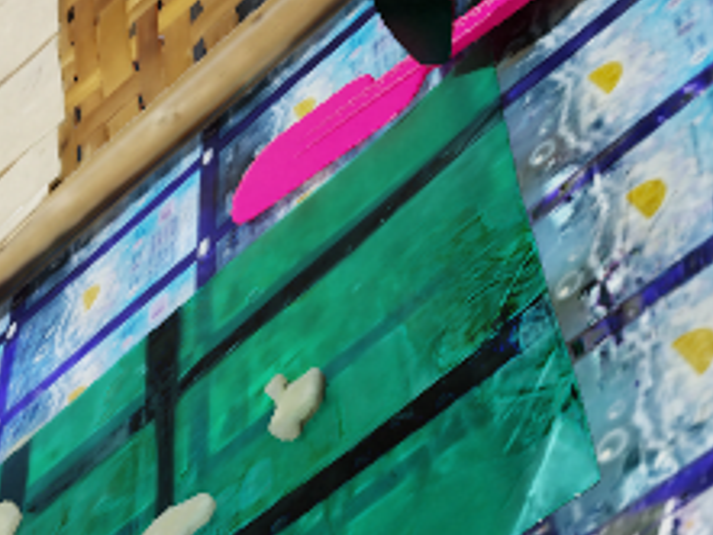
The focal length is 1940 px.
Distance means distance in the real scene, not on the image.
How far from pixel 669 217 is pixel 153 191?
1.242ft

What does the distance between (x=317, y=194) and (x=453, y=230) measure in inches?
4.48

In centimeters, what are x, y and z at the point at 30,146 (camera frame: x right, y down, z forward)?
(-16.0, -6.0, 94.9)

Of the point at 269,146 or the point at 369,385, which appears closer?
the point at 369,385

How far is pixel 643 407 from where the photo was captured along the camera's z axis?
1.620ft

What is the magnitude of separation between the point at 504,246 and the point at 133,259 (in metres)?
0.278

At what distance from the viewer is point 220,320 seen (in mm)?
722

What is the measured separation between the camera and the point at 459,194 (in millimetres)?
644

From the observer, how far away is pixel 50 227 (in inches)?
35.08

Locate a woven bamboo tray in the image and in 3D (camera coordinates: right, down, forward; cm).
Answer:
(101, 82), at (-12.3, -9.0, 93.6)

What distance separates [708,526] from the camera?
445 millimetres

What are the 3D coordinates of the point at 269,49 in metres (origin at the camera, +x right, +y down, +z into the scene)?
(-0.038, -0.095, 0.848)

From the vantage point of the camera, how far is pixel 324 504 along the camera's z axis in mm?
574

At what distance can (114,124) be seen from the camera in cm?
91.0

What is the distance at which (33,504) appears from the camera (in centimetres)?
73.8

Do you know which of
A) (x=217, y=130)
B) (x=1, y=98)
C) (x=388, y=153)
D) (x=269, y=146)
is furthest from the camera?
(x=1, y=98)

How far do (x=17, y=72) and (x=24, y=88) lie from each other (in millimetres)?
17

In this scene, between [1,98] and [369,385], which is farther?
[1,98]

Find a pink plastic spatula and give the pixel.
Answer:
(314, 133)
